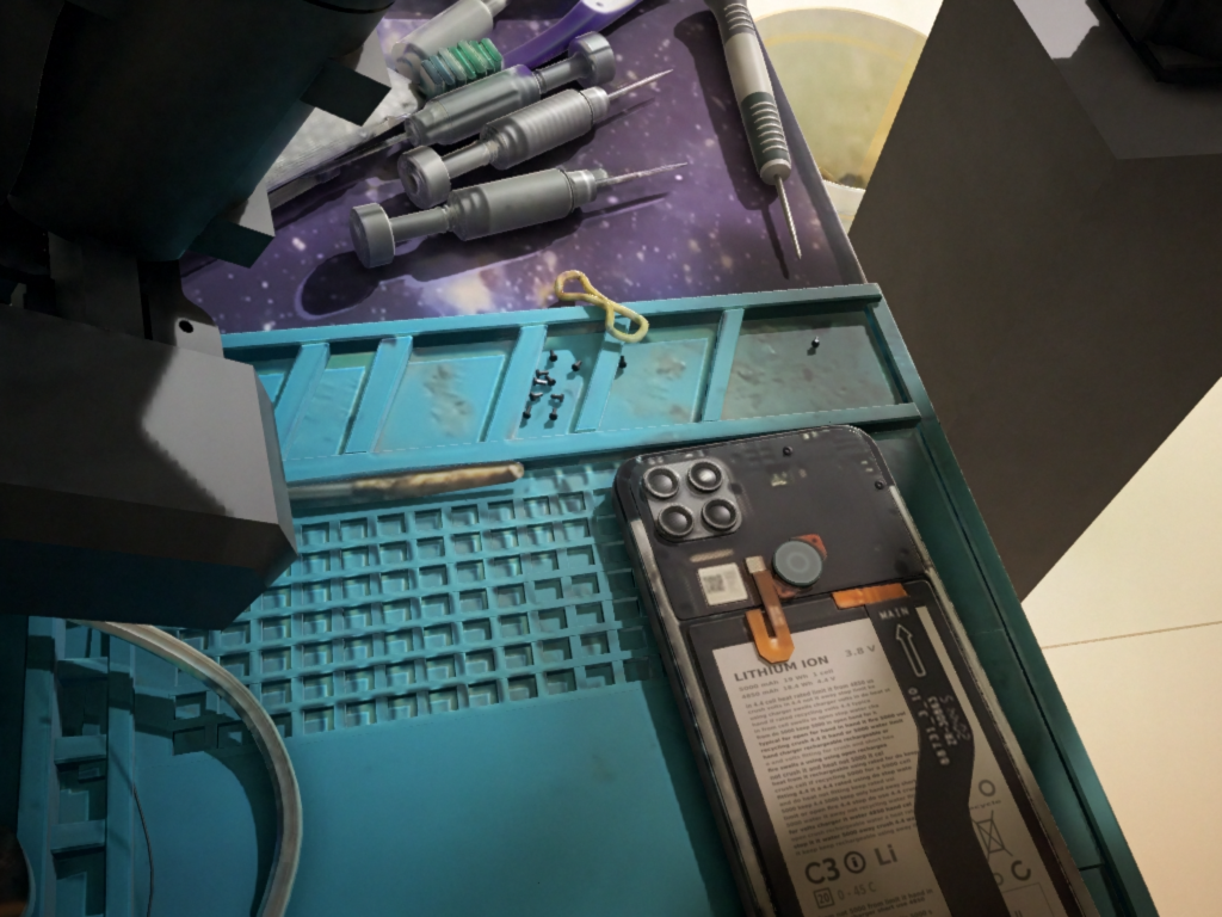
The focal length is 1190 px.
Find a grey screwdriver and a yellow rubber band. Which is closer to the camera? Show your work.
Grey screwdriver: at (470, 108), depth ≈ 37.2 cm
Yellow rubber band: at (592, 295), depth ≈ 33.8 cm
Comparison: 33.8 < 37.2
Closer: yellow rubber band
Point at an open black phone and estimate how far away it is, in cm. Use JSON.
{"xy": [795, 639], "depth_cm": 28.1}
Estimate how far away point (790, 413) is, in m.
0.334
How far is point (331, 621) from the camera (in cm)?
28.0
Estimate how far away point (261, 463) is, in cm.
20.2
